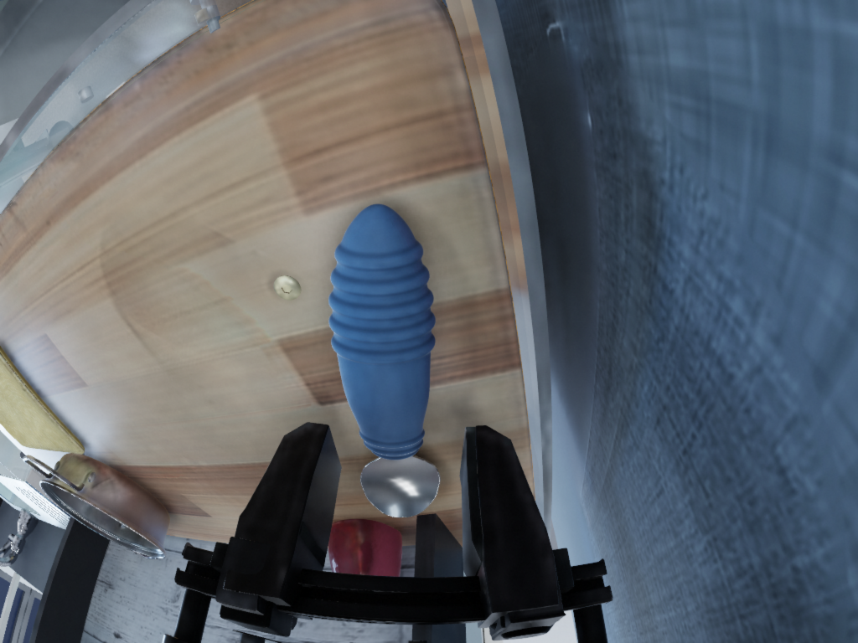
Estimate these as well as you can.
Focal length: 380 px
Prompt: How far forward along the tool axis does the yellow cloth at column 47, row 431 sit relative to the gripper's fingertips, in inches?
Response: Roughly 0.3 inches.

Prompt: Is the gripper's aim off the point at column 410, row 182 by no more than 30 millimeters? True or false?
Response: False.

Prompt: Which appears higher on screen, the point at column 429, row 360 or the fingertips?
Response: The point at column 429, row 360 is higher in the photo.

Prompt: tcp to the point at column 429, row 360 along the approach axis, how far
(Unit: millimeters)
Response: The point at column 429, row 360 is 5 millimeters ahead.

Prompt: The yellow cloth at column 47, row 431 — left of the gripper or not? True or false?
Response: True.

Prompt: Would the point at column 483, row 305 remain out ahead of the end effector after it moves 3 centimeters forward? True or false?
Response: False.

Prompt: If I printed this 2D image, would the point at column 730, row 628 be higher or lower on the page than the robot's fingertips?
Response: The point at column 730, row 628 is lower in the 2D image.

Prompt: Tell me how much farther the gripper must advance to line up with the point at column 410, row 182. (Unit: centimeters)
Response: 1.8 centimeters in the pointing direction.

